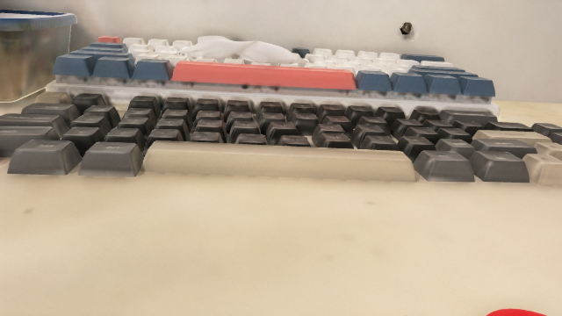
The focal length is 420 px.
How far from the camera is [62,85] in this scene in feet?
0.841

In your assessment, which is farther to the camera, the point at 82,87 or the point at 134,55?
the point at 134,55

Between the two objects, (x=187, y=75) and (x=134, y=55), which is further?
(x=134, y=55)

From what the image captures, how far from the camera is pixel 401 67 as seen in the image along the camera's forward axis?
313mm

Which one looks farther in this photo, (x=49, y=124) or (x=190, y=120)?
(x=190, y=120)

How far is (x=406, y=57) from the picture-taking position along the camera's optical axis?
13.85 inches

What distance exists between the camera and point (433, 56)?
361mm

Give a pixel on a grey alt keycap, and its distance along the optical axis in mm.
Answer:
[106, 161], 168 mm

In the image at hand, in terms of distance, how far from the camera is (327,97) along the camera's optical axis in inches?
10.72

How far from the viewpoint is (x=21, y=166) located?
0.164m

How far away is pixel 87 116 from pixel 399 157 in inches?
6.19

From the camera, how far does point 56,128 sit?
206 millimetres

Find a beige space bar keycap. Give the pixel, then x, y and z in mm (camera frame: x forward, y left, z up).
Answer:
(353, 167), at (181, -31, -4)

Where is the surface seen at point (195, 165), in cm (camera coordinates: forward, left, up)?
(17.6, 3.6, -0.3)

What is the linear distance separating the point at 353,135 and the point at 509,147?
3.09 inches

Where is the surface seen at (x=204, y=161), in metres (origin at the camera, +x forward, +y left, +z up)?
(0.176, 0.032, -0.001)

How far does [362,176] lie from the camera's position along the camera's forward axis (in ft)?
0.595

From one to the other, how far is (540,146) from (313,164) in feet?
0.424

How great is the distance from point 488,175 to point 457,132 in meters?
0.052
